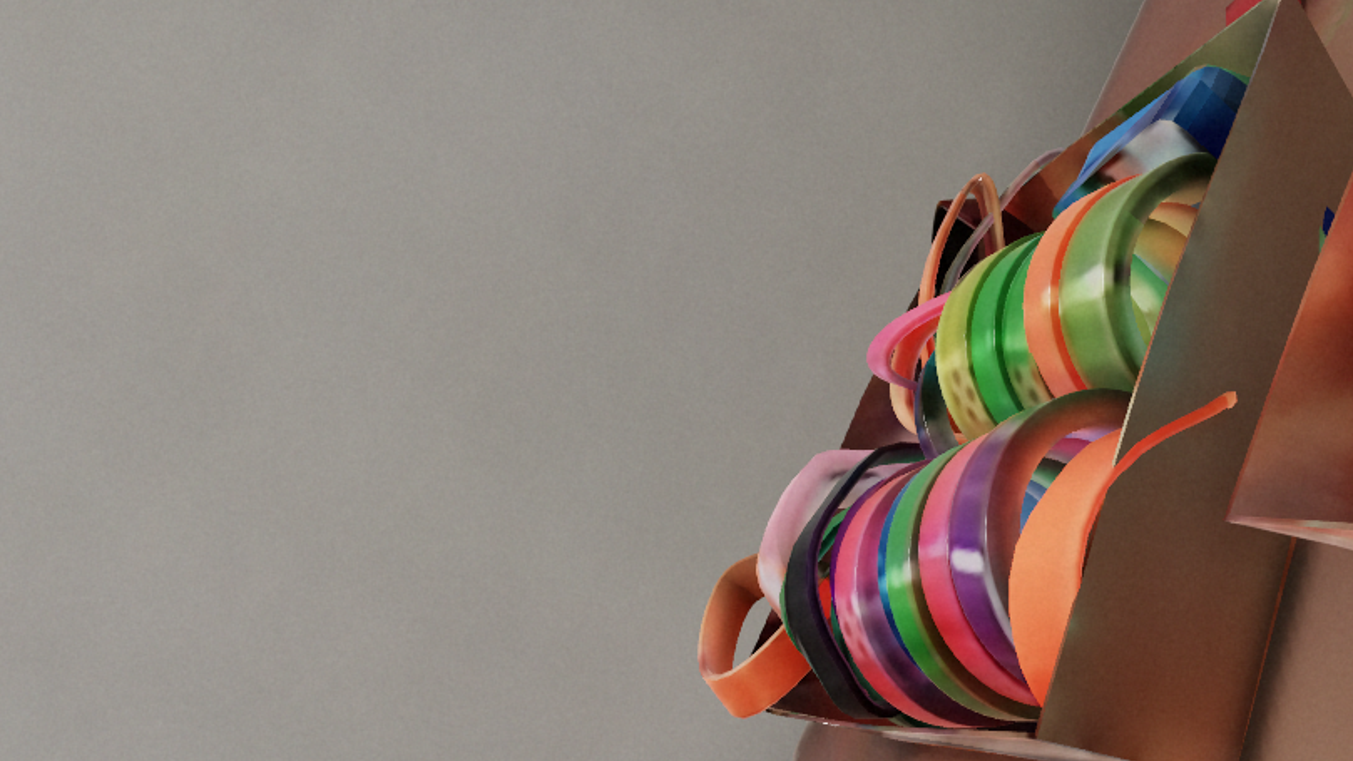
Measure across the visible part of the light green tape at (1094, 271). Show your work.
Actual size: about 3.6 cm
Edges: (1079, 376), (1155, 167)
Size in pixels = sqrt((1155 - 1079)^2 + (376 - 167)^2) = 222 px
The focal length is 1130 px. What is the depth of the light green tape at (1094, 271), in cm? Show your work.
Depth = focal length * actual size / size in pixels = 1130 * 3.6 / 222 = 18.3 cm
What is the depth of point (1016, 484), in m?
0.173
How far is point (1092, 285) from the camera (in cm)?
18.4
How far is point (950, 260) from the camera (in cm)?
30.0
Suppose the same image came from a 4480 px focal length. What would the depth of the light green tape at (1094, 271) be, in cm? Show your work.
Depth = focal length * actual size / size in pixels = 4480 * 3.6 / 222 = 72.6 cm
